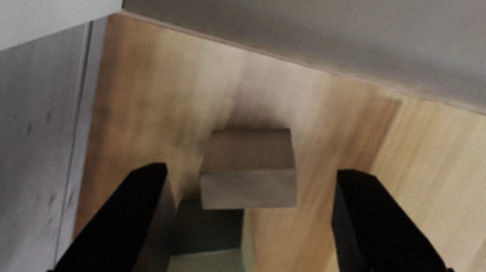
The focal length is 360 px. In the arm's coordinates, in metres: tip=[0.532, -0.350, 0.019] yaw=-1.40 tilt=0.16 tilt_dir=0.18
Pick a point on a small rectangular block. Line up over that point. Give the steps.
Small rectangular block: pixel (231, 154)
Going straight down, the gripper lands at: (256, 154)
Gap right in the picture: about -0.008 m
Gap up in the picture: about 0.011 m
Picture right, in the arm's axes = (cos(yaw), sin(yaw)) = (cos(-1.40), sin(-1.40)) = (0.170, -0.985)
Picture up, in the arm's axes = (-sin(yaw), cos(yaw)) = (0.985, 0.170)
Move = gap right * picture right + gap up * picture up = -0.008 * (0.170, -0.985) + 0.011 * (0.985, 0.170) = (0.009, 0.010) m
Goal = tip + move = (0.532, -0.350) + (0.009, 0.010) = (0.541, -0.340) m
Length of the move = sqrt(0.009^2 + 0.010^2) = 0.013 m
Lined up before moving (within 0.02 m)? 0.013 < 0.02, so yes
